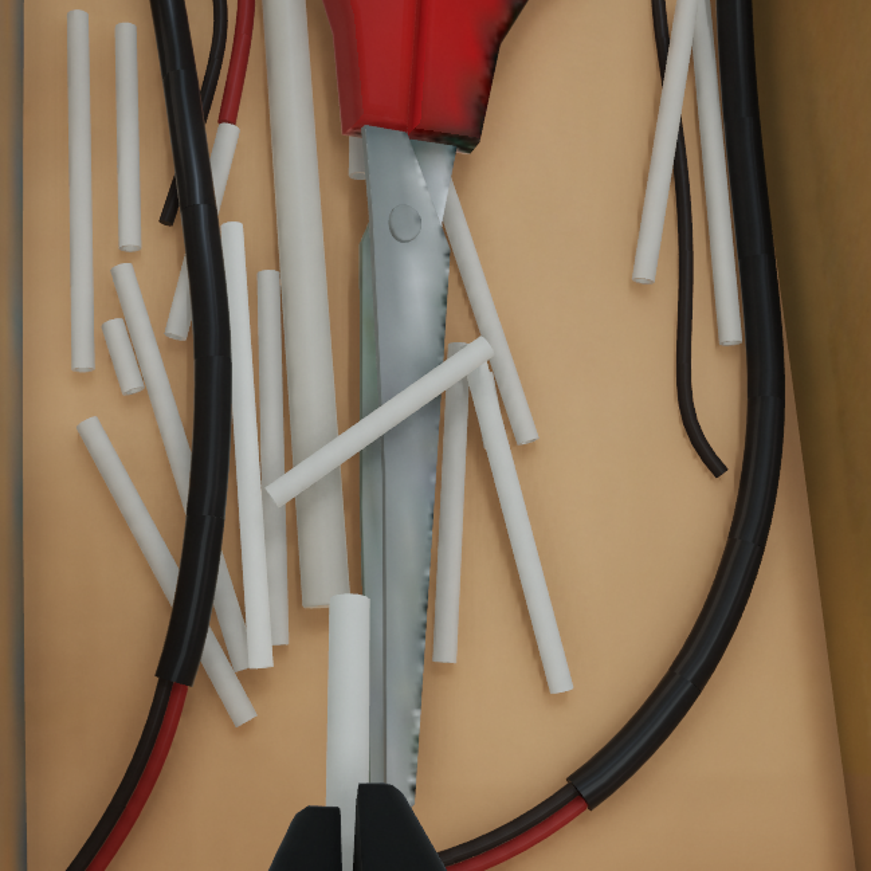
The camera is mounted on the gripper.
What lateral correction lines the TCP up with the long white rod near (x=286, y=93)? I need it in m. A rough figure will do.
0.01 m to the left
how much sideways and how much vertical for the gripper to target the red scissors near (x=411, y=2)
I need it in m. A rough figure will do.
0.01 m to the right, then 0.04 m up
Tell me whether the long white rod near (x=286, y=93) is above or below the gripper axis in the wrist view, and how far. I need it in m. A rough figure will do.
0.03 m up
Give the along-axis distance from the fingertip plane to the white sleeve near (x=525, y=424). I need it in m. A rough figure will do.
0.11 m
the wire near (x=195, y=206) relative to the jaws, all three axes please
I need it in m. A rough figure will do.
0.02 m to the left, then 0.01 m up, then 0.12 m forward
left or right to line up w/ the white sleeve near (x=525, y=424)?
right
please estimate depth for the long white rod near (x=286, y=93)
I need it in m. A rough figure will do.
0.22 m
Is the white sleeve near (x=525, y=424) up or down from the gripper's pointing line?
down
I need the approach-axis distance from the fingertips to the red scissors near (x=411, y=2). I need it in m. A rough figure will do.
0.14 m
